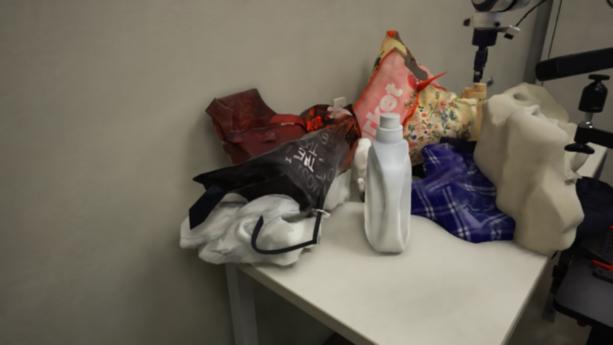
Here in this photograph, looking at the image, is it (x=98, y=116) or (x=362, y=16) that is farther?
(x=362, y=16)

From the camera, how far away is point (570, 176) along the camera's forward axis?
0.821m

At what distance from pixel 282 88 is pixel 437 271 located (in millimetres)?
683

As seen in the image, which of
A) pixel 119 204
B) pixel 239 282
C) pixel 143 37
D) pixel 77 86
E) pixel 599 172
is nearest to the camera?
pixel 77 86

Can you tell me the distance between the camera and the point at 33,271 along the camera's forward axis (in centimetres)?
78.1

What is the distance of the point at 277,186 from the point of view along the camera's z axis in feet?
2.645

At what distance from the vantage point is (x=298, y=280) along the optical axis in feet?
2.596

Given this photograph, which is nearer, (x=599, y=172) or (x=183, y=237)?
(x=183, y=237)

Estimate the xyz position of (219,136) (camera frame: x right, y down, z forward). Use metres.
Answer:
(-0.206, -0.085, 0.912)

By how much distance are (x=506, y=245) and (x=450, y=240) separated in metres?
0.124

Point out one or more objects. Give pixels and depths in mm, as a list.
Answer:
- blue plaid shirt (458,204): 945 mm
- white laundry detergent bottle (395,224): 816 mm
- printed shopping bag (314,168): 839 mm
- cream lumpy mound (548,219): 822 mm

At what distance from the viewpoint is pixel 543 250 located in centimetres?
84.7

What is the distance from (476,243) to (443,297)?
22.4 centimetres

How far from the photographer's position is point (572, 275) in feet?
2.890

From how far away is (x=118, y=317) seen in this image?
3.127ft

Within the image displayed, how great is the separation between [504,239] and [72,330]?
1023mm

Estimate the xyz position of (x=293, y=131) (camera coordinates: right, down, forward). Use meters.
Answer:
(-0.034, -0.105, 0.977)

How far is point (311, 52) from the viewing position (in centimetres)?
122.3
